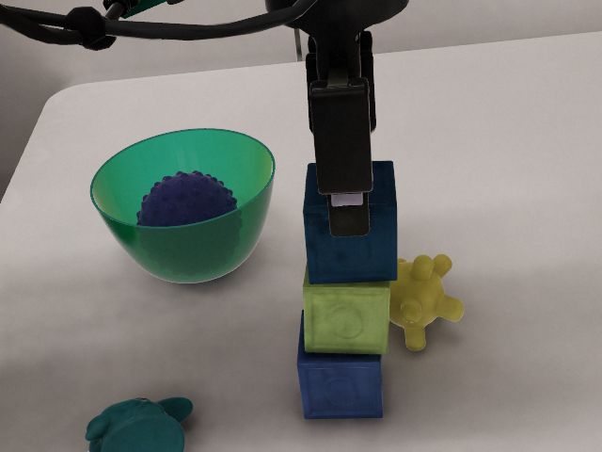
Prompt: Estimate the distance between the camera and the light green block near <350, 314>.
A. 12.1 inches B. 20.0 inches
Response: B

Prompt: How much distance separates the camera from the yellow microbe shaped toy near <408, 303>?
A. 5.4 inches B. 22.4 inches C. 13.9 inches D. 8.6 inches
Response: B

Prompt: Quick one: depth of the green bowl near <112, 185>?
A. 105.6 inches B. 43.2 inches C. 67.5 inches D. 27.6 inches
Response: D

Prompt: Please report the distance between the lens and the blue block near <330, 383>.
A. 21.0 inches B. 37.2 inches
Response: A

